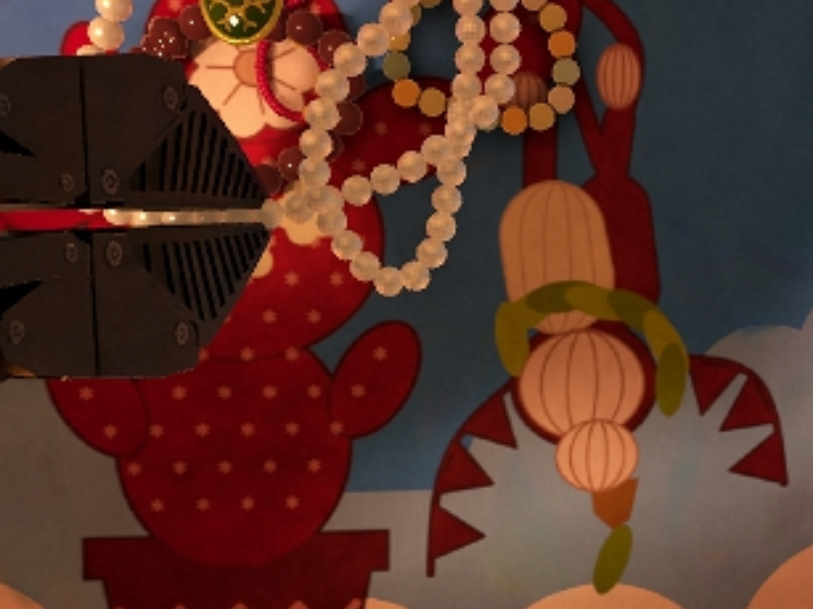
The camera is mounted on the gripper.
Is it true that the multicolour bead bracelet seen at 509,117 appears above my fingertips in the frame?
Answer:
Yes.
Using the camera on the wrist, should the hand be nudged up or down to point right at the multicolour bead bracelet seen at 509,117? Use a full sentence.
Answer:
To line up on the multicolour bead bracelet seen at 509,117, the camera view shows the gripper should go up.
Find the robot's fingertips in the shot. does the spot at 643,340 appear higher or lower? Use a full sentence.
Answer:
The spot at 643,340 is lower in the shot.
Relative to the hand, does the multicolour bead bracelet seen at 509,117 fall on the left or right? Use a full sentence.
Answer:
Horizontally, the multicolour bead bracelet seen at 509,117 is offset from the gripper to the right.
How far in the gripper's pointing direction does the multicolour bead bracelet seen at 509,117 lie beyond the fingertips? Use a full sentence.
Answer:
The approach depth from the fingertips to the multicolour bead bracelet seen at 509,117 is about 68 millimeters.
